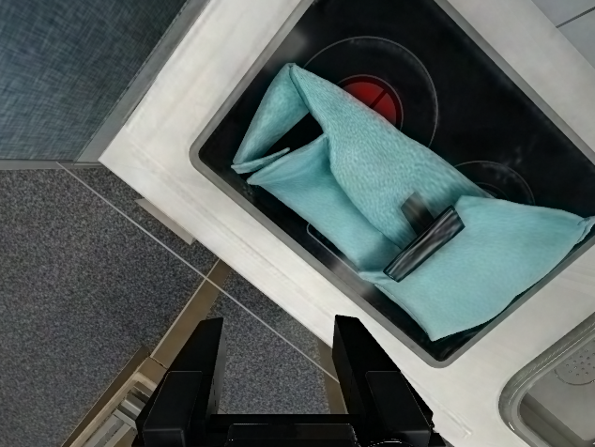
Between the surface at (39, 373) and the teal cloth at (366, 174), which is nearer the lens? The teal cloth at (366, 174).
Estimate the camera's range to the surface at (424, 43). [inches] 6.8 inches.
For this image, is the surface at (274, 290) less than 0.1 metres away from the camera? No.
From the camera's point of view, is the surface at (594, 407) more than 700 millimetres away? No.
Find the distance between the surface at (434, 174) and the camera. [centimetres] 18.0 centimetres.
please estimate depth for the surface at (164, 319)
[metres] 0.794 metres.
